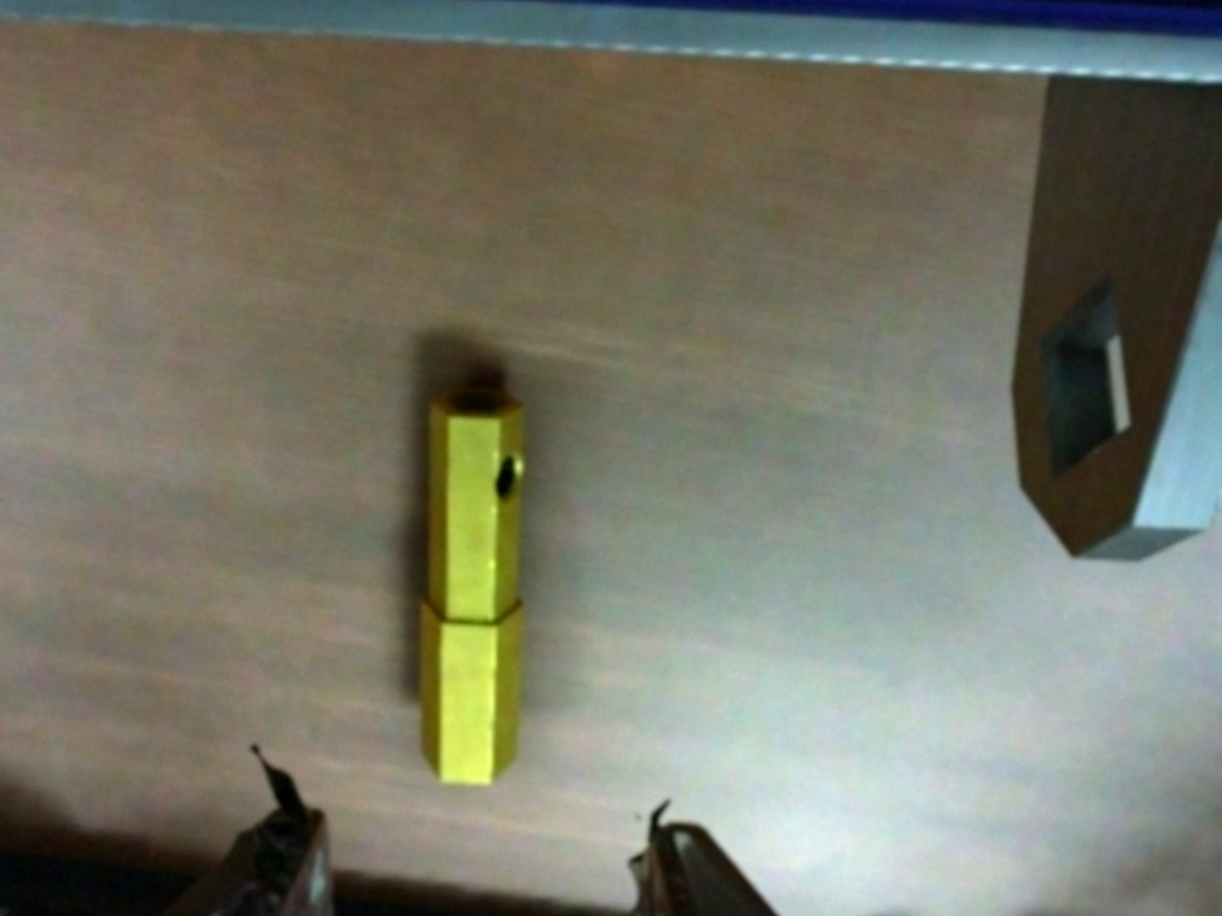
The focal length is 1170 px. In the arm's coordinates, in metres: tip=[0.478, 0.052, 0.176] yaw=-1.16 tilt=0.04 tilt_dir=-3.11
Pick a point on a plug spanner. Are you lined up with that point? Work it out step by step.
Plug spanner: at (475, 552)
Spot straight below the gripper: (541, 301)
Error right in the image ≈ -0.011 m
Error up in the image ≈ -0.047 m
Image right, in the arm's axes = (cos(yaw), sin(yaw)) = (cos(-1.16), sin(-1.16)) = (0.399, -0.917)
Image up, in the arm's axes = (-sin(yaw), cos(yaw)) = (0.917, 0.399)
Move = error right × image right + error up × image up = -0.011 × (0.399, -0.917) + (-0.047) × (0.917, 0.399) = (-0.047, -0.009) m
New position = tip + move = (0.478, 0.052) + (-0.047, -0.009) = (0.431, 0.043) m
Distance to move = √((-0.047)² + (-0.009)²) = 0.048 m
Lined up (within 0.02 m)? 0.048 ≥ 0.02, so no
